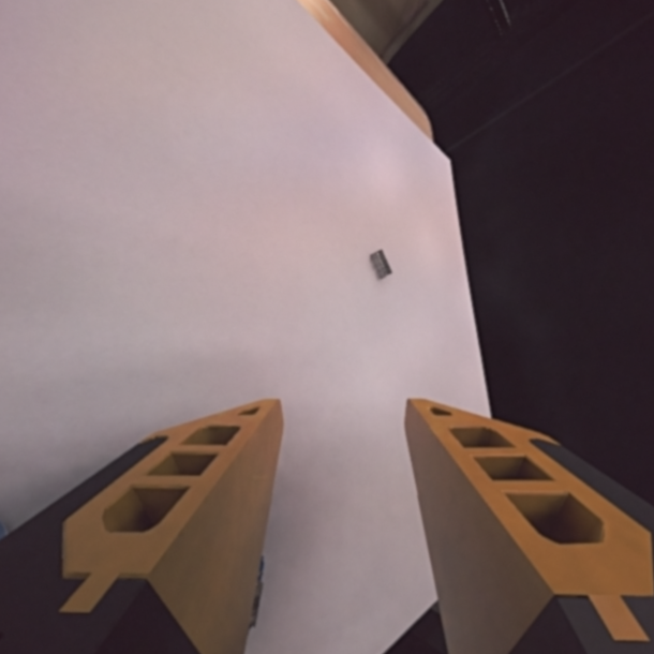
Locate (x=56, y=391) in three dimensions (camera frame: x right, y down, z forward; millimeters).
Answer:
(-98, 23, 104)

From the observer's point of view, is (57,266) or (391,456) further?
(391,456)

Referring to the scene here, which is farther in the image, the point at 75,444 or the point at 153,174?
the point at 153,174

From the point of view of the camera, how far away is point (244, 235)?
16.8cm

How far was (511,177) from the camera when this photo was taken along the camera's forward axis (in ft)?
3.424

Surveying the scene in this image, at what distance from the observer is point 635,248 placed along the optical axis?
2.700 ft

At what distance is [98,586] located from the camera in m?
0.034

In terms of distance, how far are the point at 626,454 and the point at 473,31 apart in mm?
1495

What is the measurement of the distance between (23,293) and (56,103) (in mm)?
85

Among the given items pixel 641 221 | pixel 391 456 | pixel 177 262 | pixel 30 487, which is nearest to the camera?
pixel 30 487

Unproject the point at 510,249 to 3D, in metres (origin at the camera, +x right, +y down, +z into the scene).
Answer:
(0.706, -0.299, 1.052)

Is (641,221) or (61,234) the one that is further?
(641,221)

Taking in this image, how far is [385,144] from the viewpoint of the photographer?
0.991 feet

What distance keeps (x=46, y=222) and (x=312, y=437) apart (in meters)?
0.159

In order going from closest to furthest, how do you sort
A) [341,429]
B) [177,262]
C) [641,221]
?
[177,262]
[341,429]
[641,221]

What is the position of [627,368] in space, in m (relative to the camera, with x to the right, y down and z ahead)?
(0.940, 0.127, 0.851)

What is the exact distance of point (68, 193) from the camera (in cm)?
11.8

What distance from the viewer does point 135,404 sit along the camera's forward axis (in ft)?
0.389

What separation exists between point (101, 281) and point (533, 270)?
126.0 centimetres

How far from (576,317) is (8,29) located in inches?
50.65

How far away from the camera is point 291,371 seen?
17.0 cm

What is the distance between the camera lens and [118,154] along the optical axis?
0.435ft

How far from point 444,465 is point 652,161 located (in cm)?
126.5
